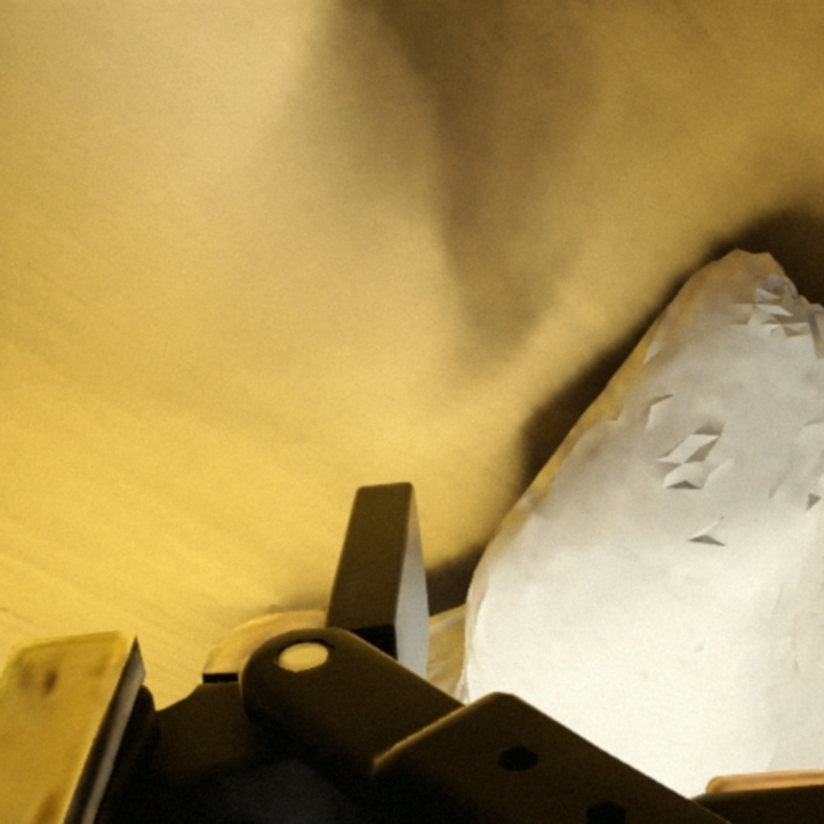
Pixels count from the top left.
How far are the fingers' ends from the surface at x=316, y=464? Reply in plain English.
Roughly 6.8 cm.
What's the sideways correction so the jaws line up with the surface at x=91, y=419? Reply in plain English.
About 9.3 cm to the left.
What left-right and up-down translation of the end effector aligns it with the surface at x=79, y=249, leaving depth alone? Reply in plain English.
Correction is 8.6 cm to the left and 3.2 cm up.
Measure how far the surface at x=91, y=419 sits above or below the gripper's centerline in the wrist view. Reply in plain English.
Just 0.2 cm up.
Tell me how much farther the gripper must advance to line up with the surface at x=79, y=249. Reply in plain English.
Looks like 1.0 cm.
